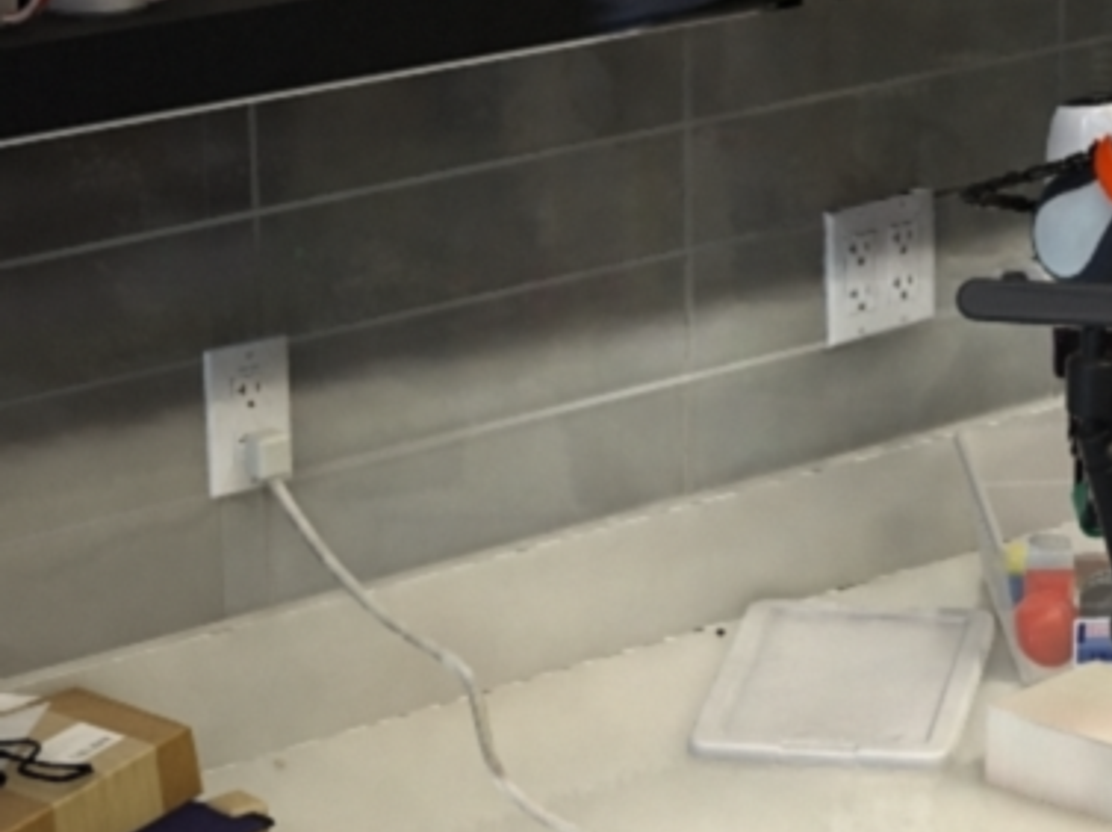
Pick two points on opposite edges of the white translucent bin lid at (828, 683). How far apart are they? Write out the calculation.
Physical span ~ 20.6 cm
Opposite edges: (714, 678), (975, 691)
Span in pixels = sqrt((975 - 714)**2 + (691 - 678)**2) = 261 px
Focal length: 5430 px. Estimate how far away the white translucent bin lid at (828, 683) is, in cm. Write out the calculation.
Depth = focal length * physical span / span in pixels = 5430 * 20.6 / 261 = 428.6 cm
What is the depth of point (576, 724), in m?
4.21
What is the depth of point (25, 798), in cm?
377.4
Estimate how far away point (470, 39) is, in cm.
370.6
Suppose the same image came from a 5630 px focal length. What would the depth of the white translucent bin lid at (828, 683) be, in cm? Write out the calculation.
Depth = focal length * physical span / span in pixels = 5630 * 20.6 / 261 = 444.4 cm
